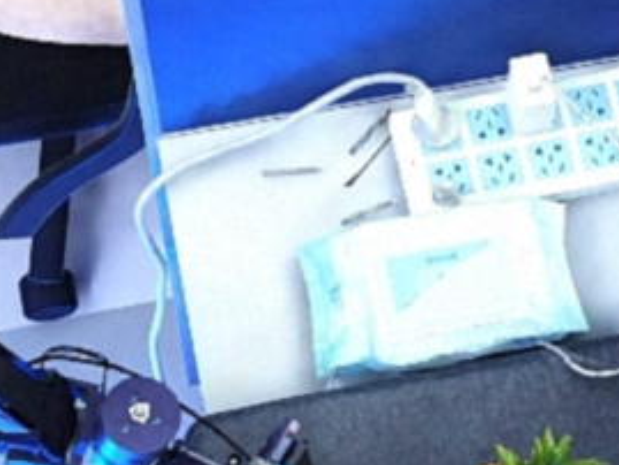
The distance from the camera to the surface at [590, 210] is 12.1 ft.
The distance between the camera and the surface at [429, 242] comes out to 11.9 ft.
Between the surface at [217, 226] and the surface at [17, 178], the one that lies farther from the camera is the surface at [17, 178].
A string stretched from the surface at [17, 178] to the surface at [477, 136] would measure 3.0 ft.
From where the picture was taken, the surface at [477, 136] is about 12.1 ft away.
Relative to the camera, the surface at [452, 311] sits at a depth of 11.9 ft.
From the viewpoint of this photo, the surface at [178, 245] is 12.1 ft away.
